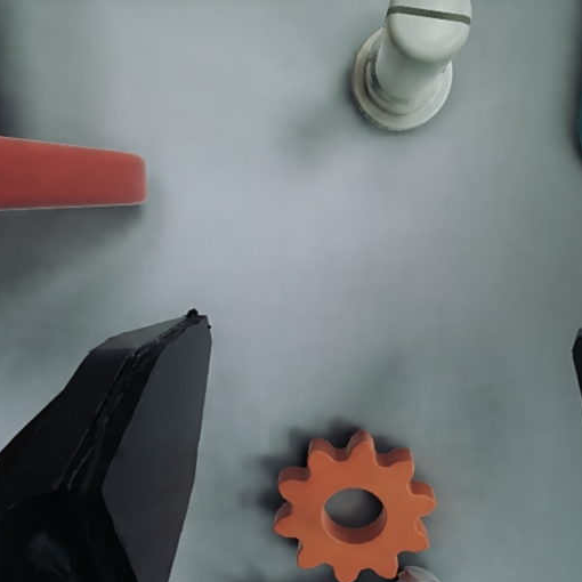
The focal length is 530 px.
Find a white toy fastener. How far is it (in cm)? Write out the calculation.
Location: (398, 99)
Opposite edges: (363, 43), (451, 72)
Size in the image = √((451 − 363)² + (72 − 43)²) = 93 px
True size ≈ 2.5 cm
Distance = focal length × true size / size in the image = 530 × 2.5 / 93 = 14.2 cm
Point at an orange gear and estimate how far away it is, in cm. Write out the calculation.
Location: (378, 556)
Opposite edges: (275, 519), (434, 495)
Size in the image = √((434 − 275)² + (519 − 495)²) = 161 px
True size ≈ 5.4 cm
Distance = focal length × true size / size in the image = 530 × 5.4 / 161 = 17.8 cm
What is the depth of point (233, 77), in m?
0.152
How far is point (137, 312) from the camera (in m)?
0.171
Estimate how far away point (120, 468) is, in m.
0.060
